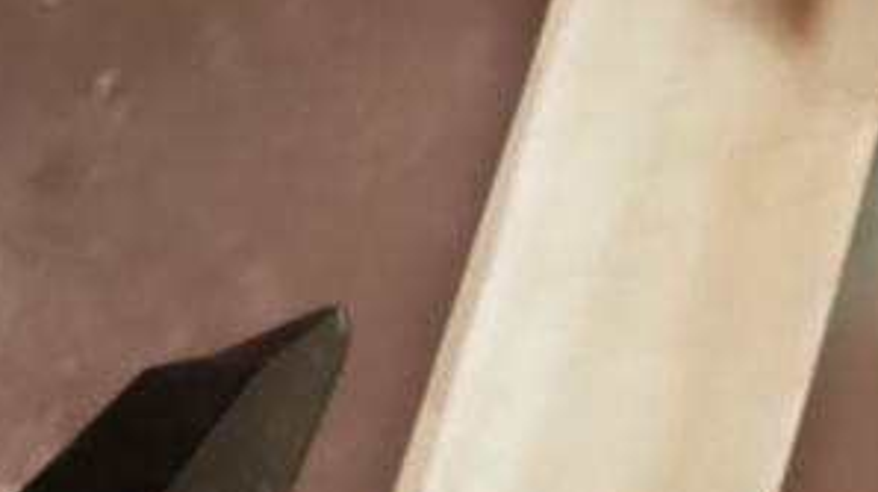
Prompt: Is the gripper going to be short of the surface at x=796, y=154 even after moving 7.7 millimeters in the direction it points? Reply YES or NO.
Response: YES.

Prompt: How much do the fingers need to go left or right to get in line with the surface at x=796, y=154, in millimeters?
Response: 26 millimeters to the right.

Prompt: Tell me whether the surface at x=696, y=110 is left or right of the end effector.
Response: Right.

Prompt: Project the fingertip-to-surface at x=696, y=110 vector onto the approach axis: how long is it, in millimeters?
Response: 25 millimeters.

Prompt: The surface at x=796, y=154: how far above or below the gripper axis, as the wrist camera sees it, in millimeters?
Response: 20 millimeters up.

